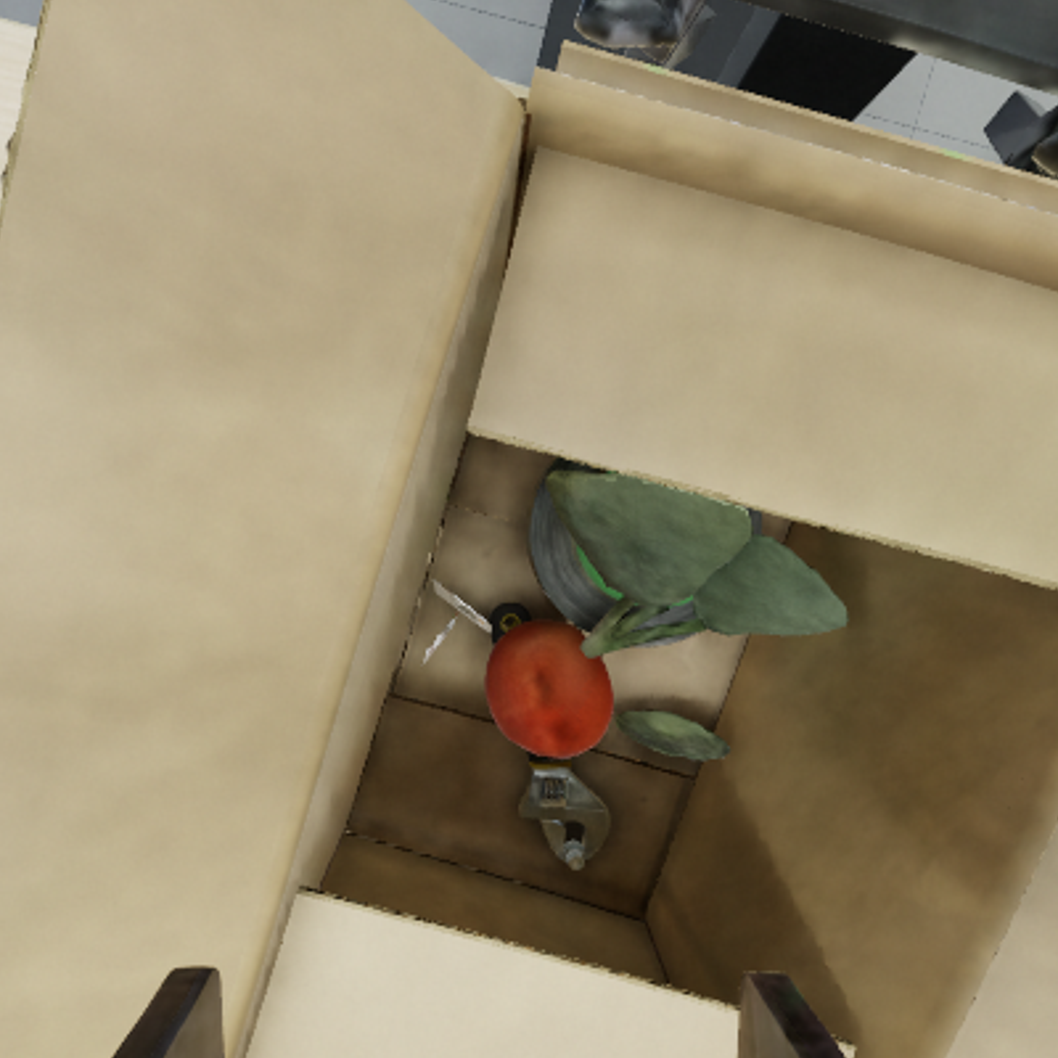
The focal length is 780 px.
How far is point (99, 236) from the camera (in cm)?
15.1
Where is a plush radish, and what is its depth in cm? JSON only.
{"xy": [535, 678], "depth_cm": 39.3}
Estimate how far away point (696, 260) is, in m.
0.220
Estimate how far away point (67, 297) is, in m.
0.151
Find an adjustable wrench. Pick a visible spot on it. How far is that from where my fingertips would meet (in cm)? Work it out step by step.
Where the fingertips would meet: at (478, 975), depth ≈ 14.1 cm
Adjustable wrench: at (564, 808), depth ≈ 47.8 cm
Ahead = object depth - fingertip depth = 47.8 - 14.1 = 33.7 cm
Right of the fingertips ≈ 5.5 cm
Down from the fingertips ≈ 4.8 cm
Total distance = √(ahead² + right² + down²) = √(33.7² + 5.5² + 4.8²) = 34.5 cm
